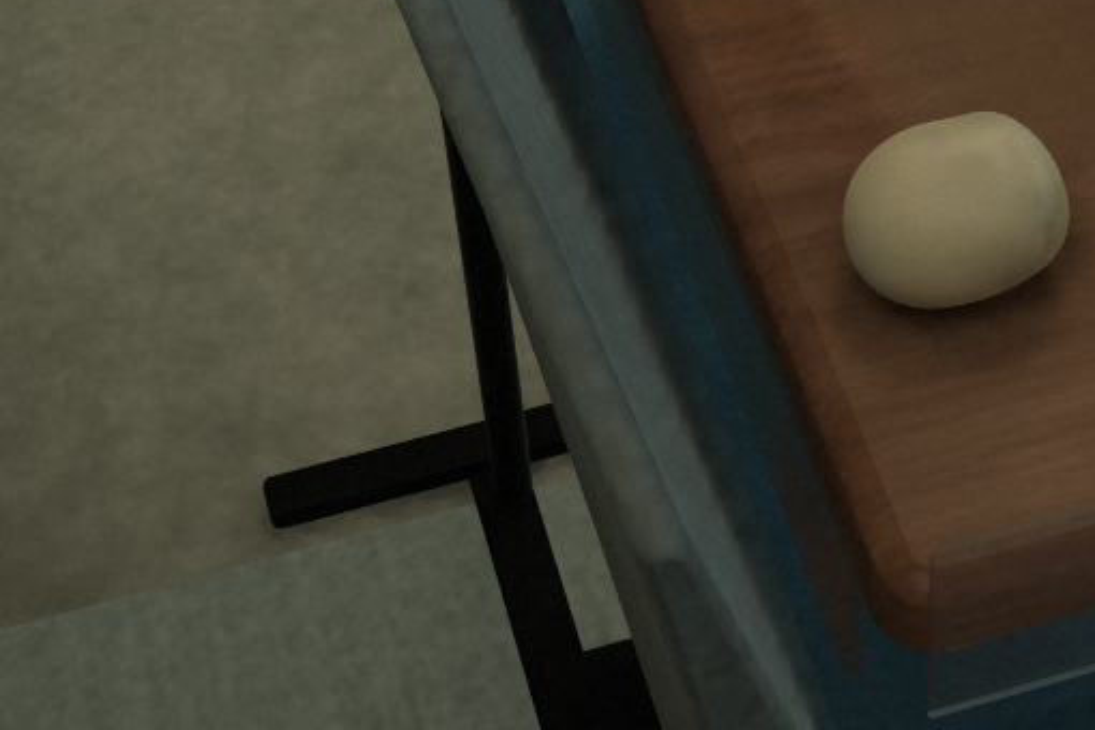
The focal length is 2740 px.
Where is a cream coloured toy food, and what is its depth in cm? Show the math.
Pixel: (986, 198)
Endpoints: (844, 239), (1062, 184)
Apparent span = sqrt((1062 - 844)^2 + (239 - 184)^2) = 225 px
Physical span: about 5.3 cm
Depth = focal length * physical span / apparent span = 2740 * 5.3 / 225 = 64.5 cm
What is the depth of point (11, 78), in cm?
164.3
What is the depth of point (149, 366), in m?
1.490
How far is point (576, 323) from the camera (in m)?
0.487
